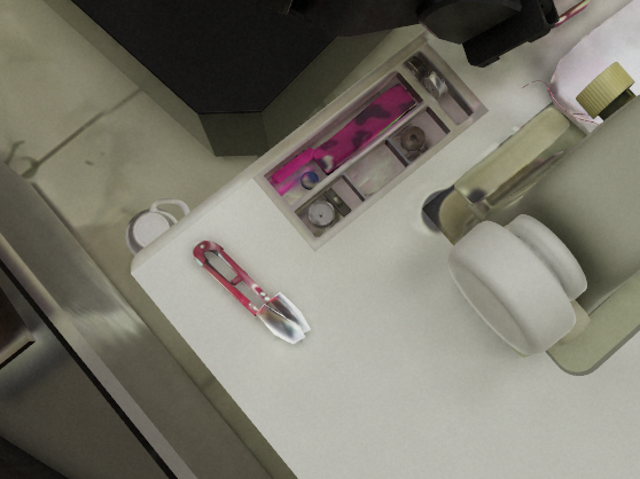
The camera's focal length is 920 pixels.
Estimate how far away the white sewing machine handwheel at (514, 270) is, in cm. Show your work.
Real size ≈ 8.2 cm
Edges: (474, 226), (568, 331)
Size in the image = sqrt((568 - 474)^2 + (331 - 226)^2) = 141 px
Distance = focal length * real size / size in the image = 920 * 8.2 / 141 = 53.5 cm
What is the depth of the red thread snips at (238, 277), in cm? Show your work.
Real size ≈ 11.0 cm
Edges: (199, 241), (304, 338)
Size in the image = sqrt((304 - 199)^2 + (338 - 241)^2) = 143 px
Distance = focal length * real size / size in the image = 920 * 11.0 / 143 = 70.8 cm
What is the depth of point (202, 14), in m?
1.298
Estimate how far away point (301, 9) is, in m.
0.609
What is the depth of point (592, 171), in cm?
51.9
